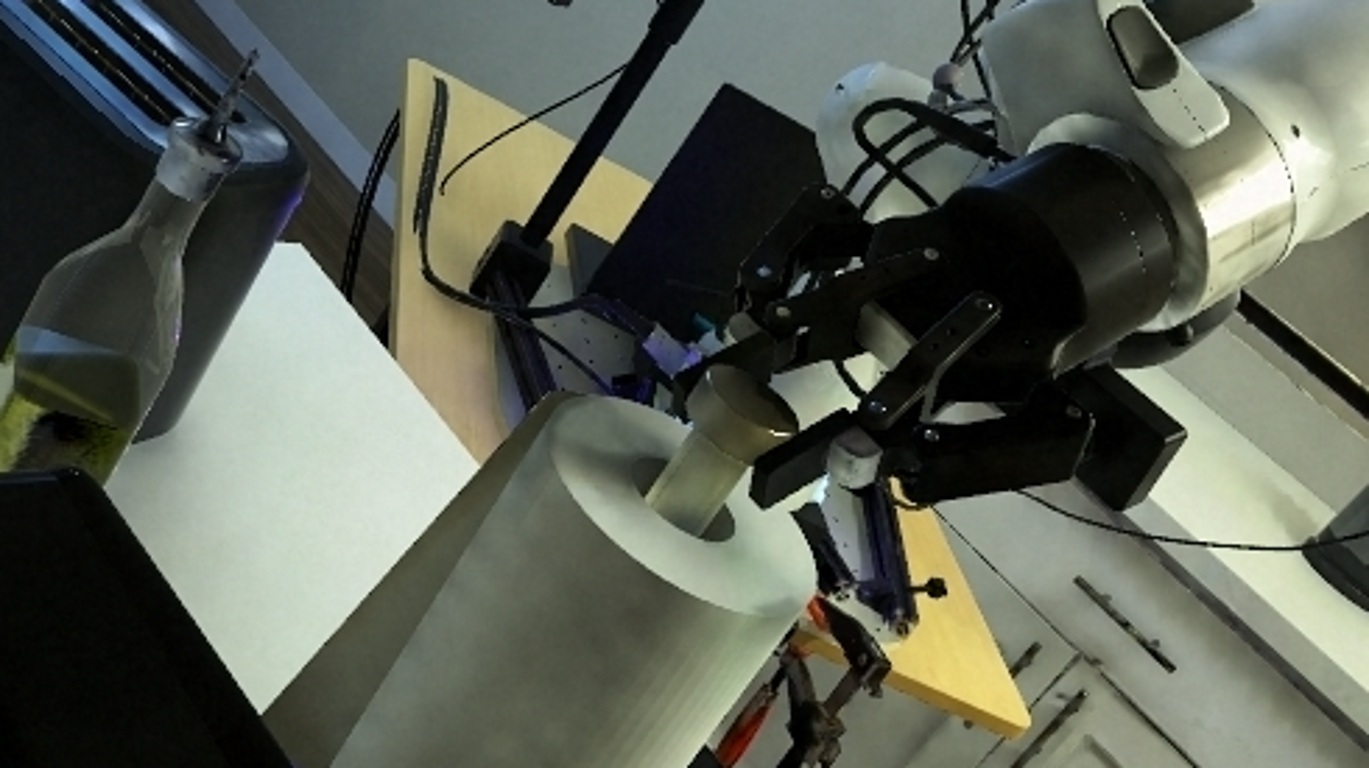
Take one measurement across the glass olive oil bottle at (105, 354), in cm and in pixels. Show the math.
Physical size ≈ 7.0 cm
Endpoints: (25, 312), (164, 385)
Size in pixels = √((164 − 25)² + (385 − 312)²) = 157 px
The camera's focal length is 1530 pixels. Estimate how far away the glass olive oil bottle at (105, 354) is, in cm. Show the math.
Distance = focal length × physical size / size in pixels = 1530 × 7.0 / 157 = 68.2 cm
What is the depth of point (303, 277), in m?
1.15
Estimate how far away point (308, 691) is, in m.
0.57
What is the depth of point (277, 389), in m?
1.00
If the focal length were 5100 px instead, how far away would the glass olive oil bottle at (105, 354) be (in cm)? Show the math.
Distance = focal length × physical size / size in pixels = 5100 × 7.0 / 157 = 227.4 cm
